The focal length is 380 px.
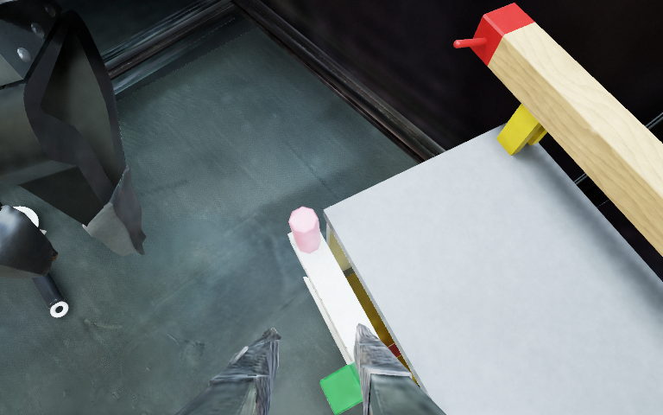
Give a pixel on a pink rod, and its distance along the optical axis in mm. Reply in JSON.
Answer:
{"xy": [302, 233], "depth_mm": 163}

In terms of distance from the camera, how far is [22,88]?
80 mm

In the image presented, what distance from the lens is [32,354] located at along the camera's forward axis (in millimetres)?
302

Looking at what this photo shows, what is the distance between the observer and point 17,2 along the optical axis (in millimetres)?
86

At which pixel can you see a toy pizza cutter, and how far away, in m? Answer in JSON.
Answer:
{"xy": [50, 292], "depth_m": 0.312}

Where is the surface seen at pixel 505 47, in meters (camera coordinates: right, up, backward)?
(0.082, 0.075, -0.177)

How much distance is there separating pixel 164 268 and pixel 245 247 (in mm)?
72

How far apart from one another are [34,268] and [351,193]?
0.265 meters

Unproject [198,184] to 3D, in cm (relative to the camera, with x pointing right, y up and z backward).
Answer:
(-13.0, 2.2, -36.9)

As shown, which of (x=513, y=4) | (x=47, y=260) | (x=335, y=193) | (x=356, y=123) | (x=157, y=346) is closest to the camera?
(x=47, y=260)

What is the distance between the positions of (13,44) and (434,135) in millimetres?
353

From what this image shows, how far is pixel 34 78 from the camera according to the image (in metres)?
0.084

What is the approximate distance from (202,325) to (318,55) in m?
0.304

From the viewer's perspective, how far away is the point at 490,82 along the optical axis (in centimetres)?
28.7

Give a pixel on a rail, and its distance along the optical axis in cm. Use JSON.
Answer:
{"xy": [538, 80], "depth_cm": 16.9}

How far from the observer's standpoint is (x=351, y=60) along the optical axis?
0.410 meters

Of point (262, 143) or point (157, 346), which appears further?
point (262, 143)

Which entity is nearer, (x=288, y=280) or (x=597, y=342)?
(x=597, y=342)

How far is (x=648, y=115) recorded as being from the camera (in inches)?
8.64

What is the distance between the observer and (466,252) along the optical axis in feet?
0.601
